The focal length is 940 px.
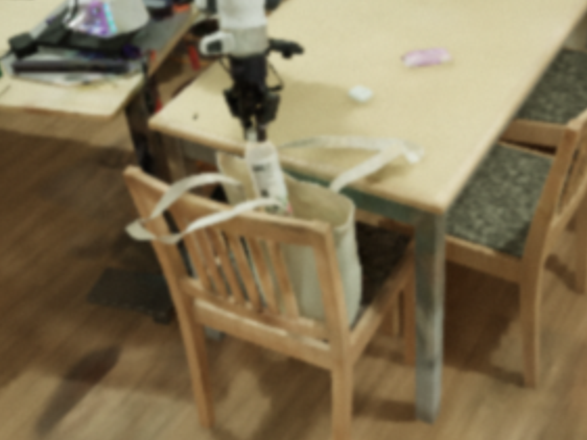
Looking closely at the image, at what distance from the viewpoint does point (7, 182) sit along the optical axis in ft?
11.250

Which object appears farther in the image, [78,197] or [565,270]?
[78,197]

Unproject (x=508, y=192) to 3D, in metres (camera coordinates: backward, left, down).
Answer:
(-2.446, -0.560, -0.070)

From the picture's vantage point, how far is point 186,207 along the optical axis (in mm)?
1867

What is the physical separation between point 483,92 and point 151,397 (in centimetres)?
121.6

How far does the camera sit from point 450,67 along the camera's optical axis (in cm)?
232.5

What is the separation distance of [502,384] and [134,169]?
119.7 centimetres

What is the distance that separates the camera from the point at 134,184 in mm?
1956

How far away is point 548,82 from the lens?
2.819 meters

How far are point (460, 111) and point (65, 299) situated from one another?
4.654 feet

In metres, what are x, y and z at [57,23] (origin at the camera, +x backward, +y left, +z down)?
(-2.507, 0.615, -0.511)

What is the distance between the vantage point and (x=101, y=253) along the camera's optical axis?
10.134 ft

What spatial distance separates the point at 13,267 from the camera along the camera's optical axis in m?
3.072

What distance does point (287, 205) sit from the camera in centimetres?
195.6

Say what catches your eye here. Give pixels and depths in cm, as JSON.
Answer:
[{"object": "plastic bottle", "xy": [270, 186], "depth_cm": 191.6}]

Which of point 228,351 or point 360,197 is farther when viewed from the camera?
point 228,351

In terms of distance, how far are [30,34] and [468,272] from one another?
1.428m
